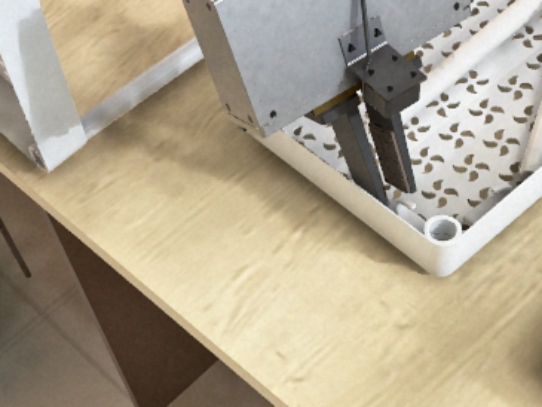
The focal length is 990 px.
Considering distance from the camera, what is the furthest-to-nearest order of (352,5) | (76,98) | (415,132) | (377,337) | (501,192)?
(76,98) → (415,132) → (501,192) → (377,337) → (352,5)

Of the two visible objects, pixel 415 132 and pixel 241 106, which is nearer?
pixel 241 106

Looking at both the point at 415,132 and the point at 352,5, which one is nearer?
the point at 352,5

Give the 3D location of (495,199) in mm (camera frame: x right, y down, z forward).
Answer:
(140, -2, 631)

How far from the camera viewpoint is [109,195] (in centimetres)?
68.2

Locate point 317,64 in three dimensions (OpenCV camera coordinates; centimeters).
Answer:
(2.5, -7.5, 54.7)

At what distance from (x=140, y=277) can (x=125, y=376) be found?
764mm

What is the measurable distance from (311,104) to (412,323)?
147 millimetres

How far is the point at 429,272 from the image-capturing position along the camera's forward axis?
2.012 feet

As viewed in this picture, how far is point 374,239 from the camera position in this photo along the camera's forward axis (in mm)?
636

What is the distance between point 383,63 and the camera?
21.79 inches

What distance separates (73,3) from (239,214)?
0.885 ft

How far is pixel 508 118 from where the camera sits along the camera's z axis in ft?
2.229

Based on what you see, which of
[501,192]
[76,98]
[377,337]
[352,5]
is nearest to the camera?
[352,5]

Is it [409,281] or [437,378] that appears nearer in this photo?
[437,378]

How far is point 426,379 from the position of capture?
1.876 feet

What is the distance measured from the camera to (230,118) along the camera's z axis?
574 mm

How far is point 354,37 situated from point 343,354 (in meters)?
0.183

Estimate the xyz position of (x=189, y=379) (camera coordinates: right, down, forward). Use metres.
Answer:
(-0.126, 0.272, 1.509)

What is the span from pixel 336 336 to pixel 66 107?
239 millimetres

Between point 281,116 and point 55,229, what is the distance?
602 millimetres

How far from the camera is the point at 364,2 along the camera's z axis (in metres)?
0.540

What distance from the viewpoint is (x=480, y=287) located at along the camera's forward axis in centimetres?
60.6
